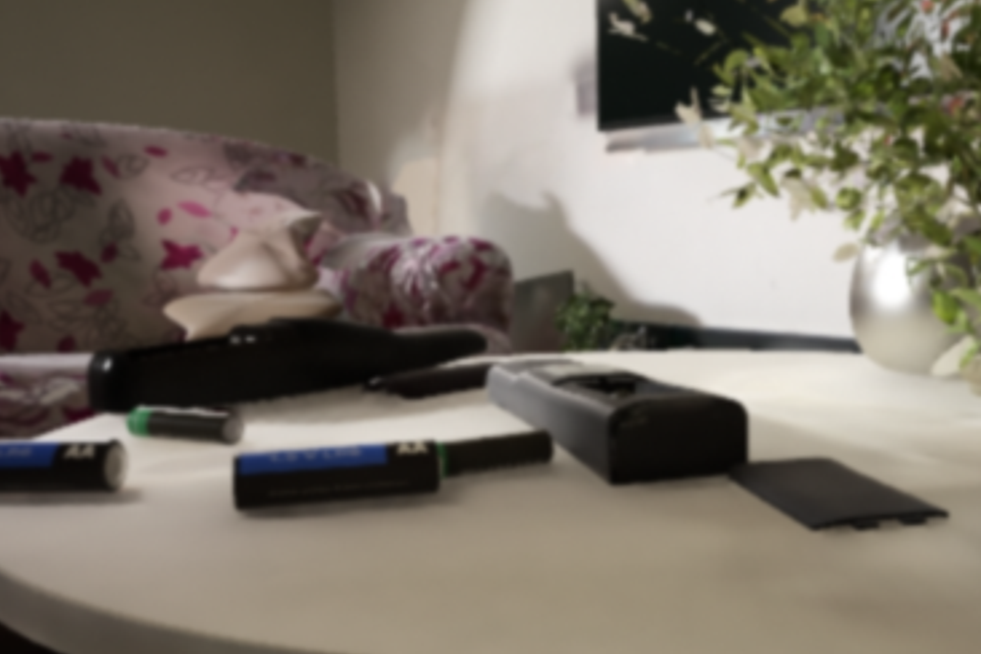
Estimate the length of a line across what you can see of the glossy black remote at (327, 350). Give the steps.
Actual size ≈ 18.0 cm
Edges: (85, 385), (476, 330)
Size in pixels = √((476 - 85)² + (385 - 330)²) = 395 px
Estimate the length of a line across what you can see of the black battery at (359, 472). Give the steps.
Actual size ≈ 4.9 cm
Edges: (233, 483), (441, 465)
Size in pixels = √((441 - 233)² + (483 - 465)²) = 209 px
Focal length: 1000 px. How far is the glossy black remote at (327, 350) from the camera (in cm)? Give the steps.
Depth = focal length · actual size / size in pixels = 1000 · 18.0 / 395 = 45.6 cm
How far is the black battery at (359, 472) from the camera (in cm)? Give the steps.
Depth = focal length · actual size / size in pixels = 1000 · 4.9 / 209 = 23.4 cm
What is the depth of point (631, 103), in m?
2.263
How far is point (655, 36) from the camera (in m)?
2.189
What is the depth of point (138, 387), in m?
0.372
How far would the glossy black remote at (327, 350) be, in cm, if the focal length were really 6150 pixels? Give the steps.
Depth = focal length · actual size / size in pixels = 6150 · 18.0 / 395 = 280.3 cm
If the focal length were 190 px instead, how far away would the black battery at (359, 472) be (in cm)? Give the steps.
Depth = focal length · actual size / size in pixels = 190 · 4.9 / 209 = 4.5 cm
